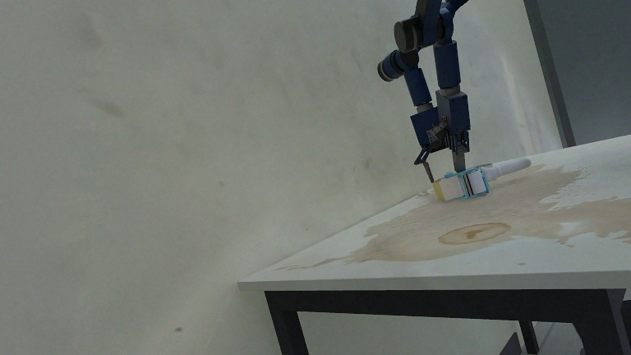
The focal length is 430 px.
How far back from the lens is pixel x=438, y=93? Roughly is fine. Roughly 95 centimeters.
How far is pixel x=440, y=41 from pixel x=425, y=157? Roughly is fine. Roughly 31 centimeters.
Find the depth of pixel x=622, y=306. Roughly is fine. Roughly 103 centimeters.
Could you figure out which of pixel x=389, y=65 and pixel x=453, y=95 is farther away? Pixel x=389, y=65.
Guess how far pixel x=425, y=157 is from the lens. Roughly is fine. Roughly 109 centimeters.
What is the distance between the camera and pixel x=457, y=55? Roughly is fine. Roughly 88 centimeters.
